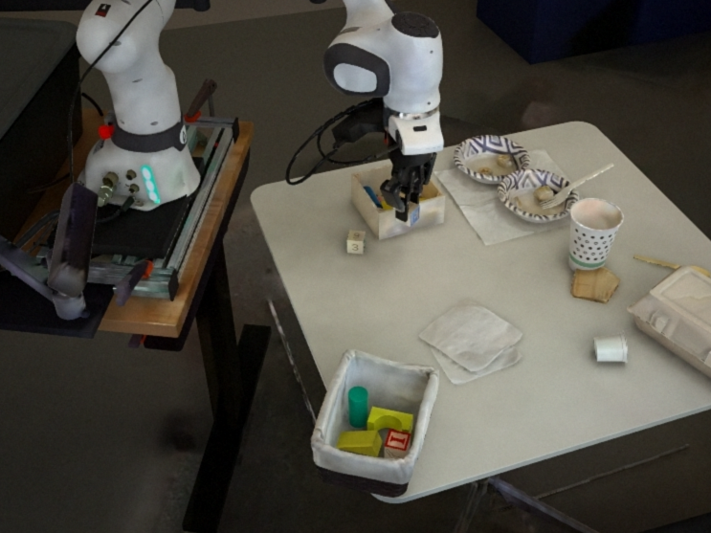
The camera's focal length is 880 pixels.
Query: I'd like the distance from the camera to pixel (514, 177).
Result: 1.67 m
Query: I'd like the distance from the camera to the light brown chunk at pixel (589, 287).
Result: 1.48 m
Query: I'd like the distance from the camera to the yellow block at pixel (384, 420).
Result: 1.26 m
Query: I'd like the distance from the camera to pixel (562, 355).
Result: 1.38 m
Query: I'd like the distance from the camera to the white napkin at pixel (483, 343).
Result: 1.40 m
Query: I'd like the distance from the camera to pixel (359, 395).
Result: 1.24 m
